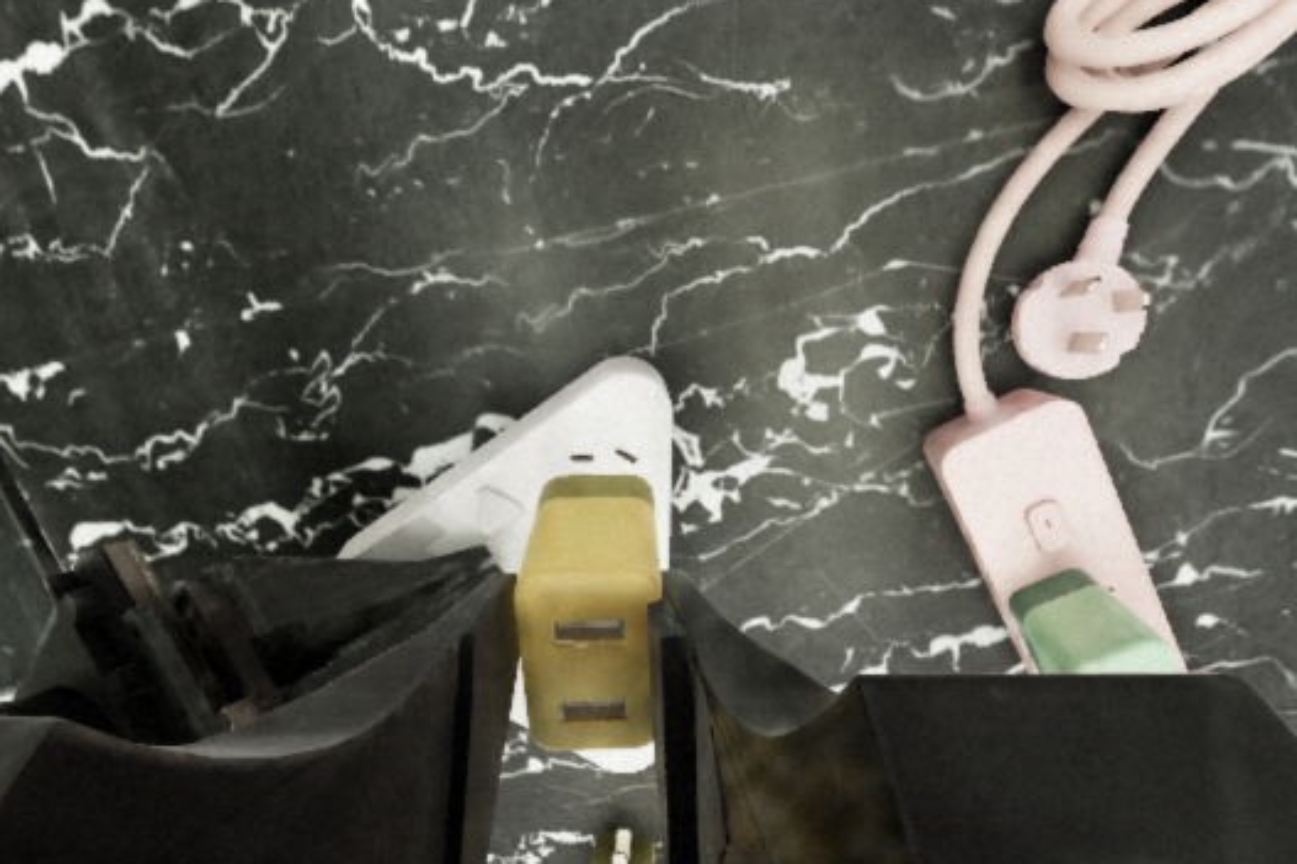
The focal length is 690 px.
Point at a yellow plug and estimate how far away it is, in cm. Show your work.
Position in the image: (604, 537)
Endpoints: (588, 475), (588, 750)
Apparent size = 750 - 475 = 275 px
True size ≈ 5.7 cm
Depth = focal length * true size / apparent size = 690 * 5.7 / 275 = 14.3 cm
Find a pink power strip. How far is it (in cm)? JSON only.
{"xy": [993, 456], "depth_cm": 21.5}
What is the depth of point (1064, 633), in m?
0.197
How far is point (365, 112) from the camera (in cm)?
22.8
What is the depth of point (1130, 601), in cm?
22.5
